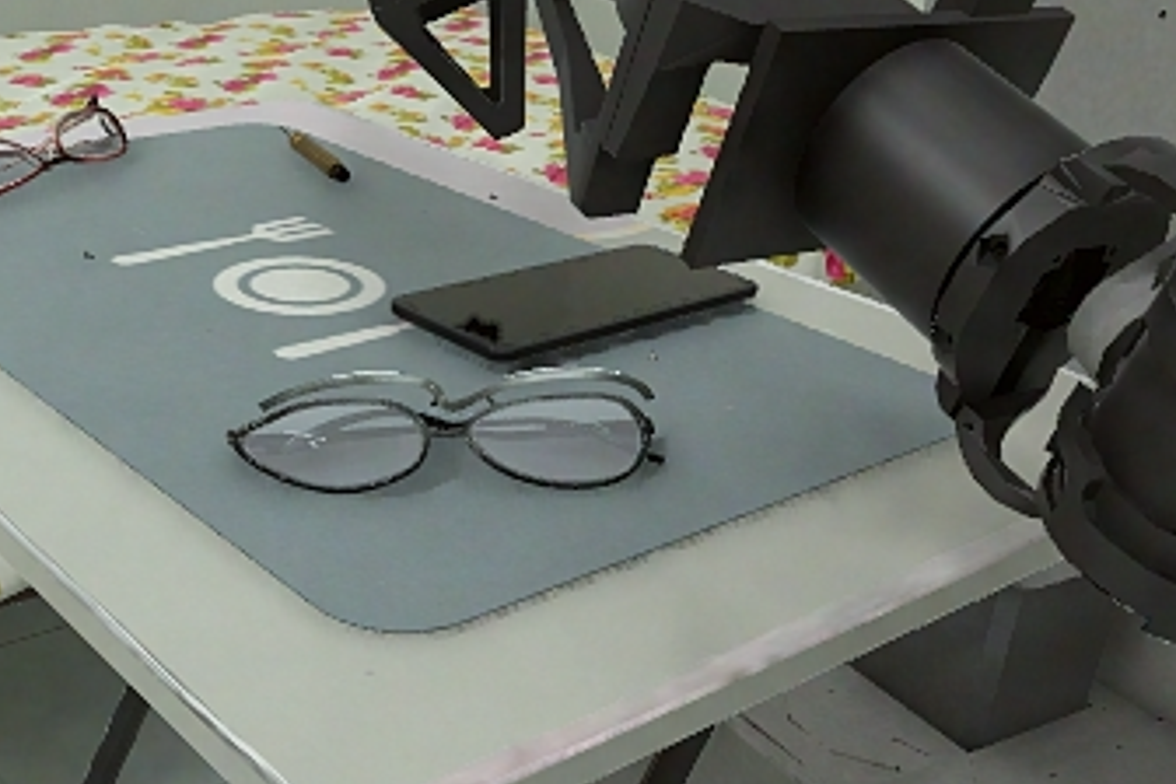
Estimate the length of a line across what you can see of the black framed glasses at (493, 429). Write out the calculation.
Actual span ≈ 14.3 cm
Edges: (224, 434), (654, 427)
Apparent span = √((654 - 224)² + (434 - 427)²) = 430 px
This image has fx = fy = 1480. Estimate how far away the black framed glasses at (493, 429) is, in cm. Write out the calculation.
Depth = focal length × actual span / apparent span = 1480 × 14.3 / 430 = 49.2 cm
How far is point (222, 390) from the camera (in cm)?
53.7
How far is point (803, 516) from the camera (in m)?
0.483
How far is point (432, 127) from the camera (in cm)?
161.2
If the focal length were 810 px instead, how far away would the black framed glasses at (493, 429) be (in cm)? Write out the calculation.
Depth = focal length × actual span / apparent span = 810 × 14.3 / 430 = 26.9 cm
